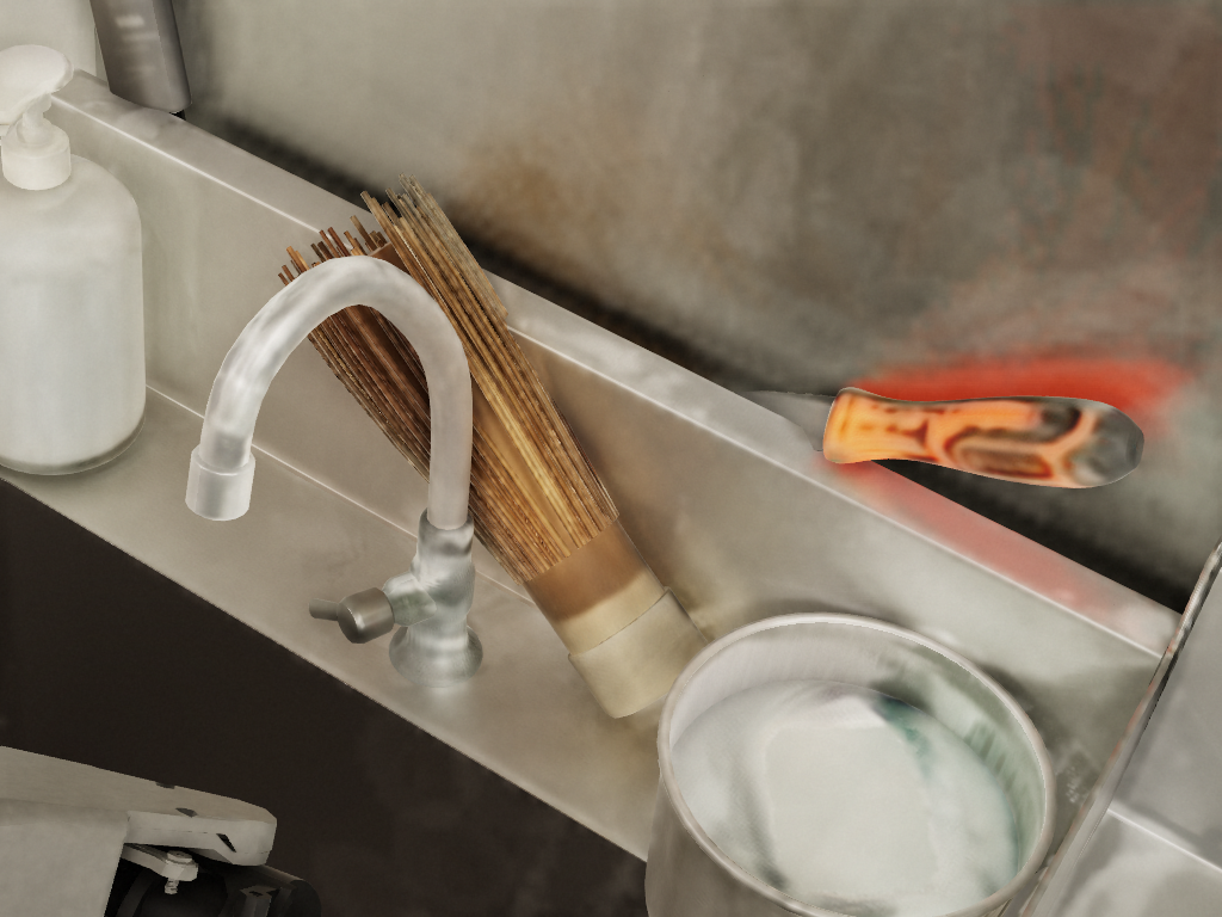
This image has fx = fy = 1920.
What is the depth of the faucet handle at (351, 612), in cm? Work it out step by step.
Actual size ≈ 2.2 cm
Opposite edges: (348, 595), (357, 643)
Apparent size = sqrt((357 - 348)^2 + (643 - 595)^2) = 49 px
Distance = focal length * actual size / apparent size = 1920 * 2.2 / 49 = 86.2 cm
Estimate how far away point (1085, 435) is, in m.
0.733
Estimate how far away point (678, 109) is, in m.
0.801
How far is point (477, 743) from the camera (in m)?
0.880
